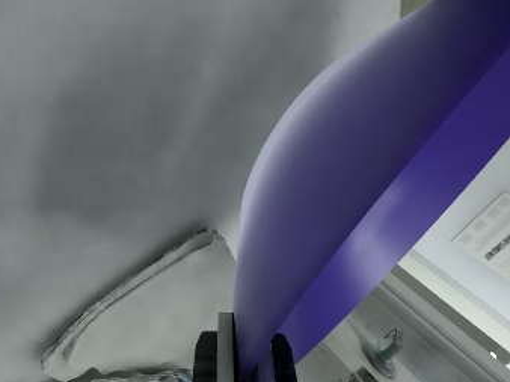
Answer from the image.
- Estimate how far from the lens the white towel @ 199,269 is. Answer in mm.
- about 252 millimetres
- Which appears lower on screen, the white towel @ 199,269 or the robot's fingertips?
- the robot's fingertips
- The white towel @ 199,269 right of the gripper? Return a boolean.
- false
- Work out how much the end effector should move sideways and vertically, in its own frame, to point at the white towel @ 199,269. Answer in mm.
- 24 millimetres to the left, 71 millimetres down
